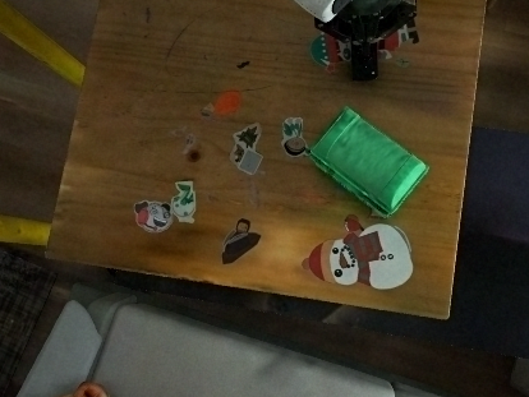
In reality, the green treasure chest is 82mm wide.
